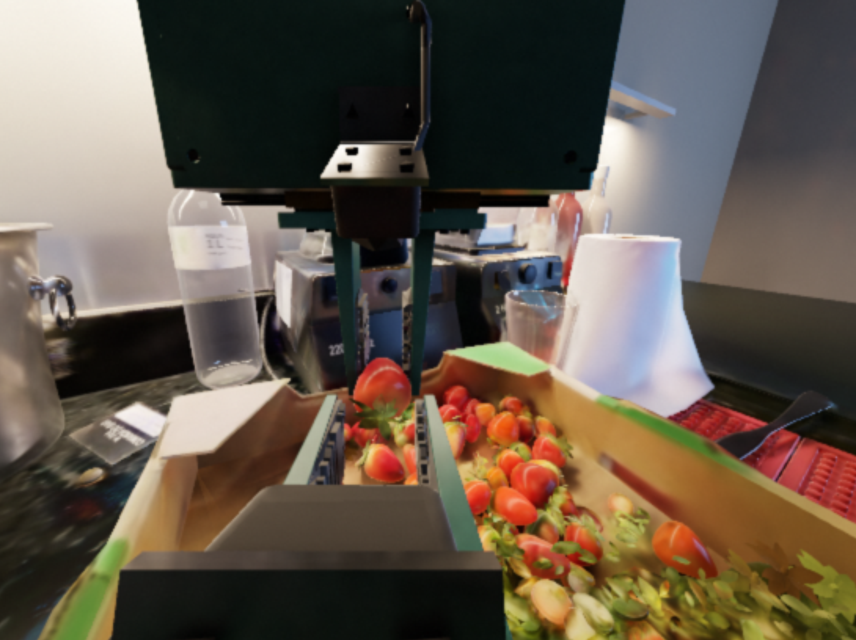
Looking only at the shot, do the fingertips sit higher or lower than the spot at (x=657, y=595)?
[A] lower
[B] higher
B
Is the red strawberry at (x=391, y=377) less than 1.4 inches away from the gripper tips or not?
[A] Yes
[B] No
A
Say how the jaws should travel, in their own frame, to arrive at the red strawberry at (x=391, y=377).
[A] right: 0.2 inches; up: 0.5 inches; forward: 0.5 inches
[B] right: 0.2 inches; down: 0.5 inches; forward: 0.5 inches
A
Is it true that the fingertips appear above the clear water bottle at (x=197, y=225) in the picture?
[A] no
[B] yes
A
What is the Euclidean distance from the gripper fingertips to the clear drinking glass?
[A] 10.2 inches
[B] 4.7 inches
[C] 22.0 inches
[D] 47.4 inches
A
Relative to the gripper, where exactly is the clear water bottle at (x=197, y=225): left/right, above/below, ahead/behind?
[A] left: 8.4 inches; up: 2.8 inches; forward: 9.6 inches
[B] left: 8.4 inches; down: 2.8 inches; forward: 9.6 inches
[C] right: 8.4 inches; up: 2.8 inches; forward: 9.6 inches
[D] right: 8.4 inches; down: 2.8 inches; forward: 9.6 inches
A
